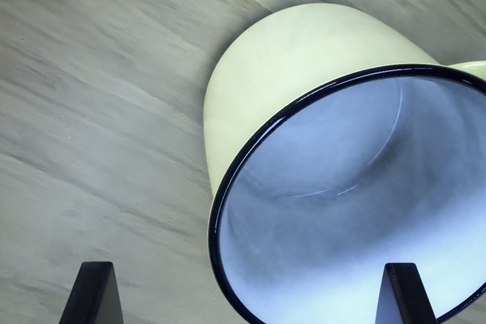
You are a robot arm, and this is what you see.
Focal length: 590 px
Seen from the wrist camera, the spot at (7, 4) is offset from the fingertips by 0.083 metres left.
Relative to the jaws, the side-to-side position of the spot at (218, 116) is 0.010 metres left.
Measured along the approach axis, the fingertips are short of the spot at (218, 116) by 0.056 metres.
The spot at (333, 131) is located 0.102 metres from the end effector's fingertips.
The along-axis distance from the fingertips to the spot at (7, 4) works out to 0.090 metres.
